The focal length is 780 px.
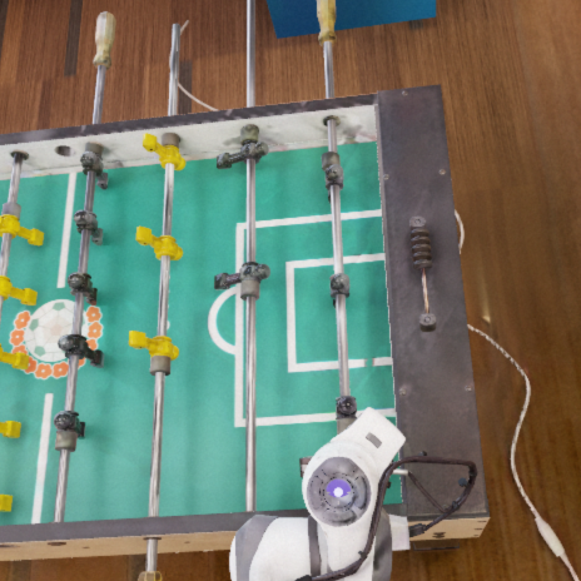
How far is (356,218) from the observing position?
4.614ft

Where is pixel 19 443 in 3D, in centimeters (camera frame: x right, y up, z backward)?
(-46.0, -26.1, -135.2)

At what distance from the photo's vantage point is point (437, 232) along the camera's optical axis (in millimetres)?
1245

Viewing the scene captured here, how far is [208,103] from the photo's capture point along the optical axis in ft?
8.19

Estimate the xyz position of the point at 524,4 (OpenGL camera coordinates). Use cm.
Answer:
(74.2, 90.9, -243.7)

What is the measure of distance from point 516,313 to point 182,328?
1.04 meters

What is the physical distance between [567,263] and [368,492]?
145.3cm

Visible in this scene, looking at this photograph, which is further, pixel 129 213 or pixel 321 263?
pixel 129 213

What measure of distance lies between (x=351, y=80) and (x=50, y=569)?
163.5 cm

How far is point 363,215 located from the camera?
55.34 inches

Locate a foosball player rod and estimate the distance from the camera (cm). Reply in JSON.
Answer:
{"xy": [332, 168], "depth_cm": 132.6}

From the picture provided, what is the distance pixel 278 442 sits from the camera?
127.5 centimetres

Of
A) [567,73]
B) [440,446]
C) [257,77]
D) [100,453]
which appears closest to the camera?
[440,446]

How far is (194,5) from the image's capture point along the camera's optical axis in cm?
266.4

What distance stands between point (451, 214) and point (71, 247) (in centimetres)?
71.1

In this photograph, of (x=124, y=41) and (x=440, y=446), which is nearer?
(x=440, y=446)

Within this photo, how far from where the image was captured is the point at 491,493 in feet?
6.22

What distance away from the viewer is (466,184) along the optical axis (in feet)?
7.31
